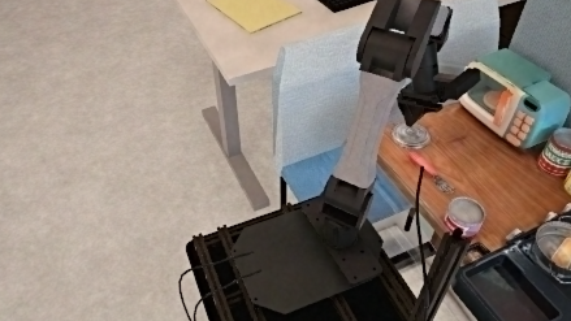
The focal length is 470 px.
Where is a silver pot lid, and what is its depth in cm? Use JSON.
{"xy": [405, 133], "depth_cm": 111.7}
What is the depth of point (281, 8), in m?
1.600
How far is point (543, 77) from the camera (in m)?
1.051
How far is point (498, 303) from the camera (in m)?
0.812
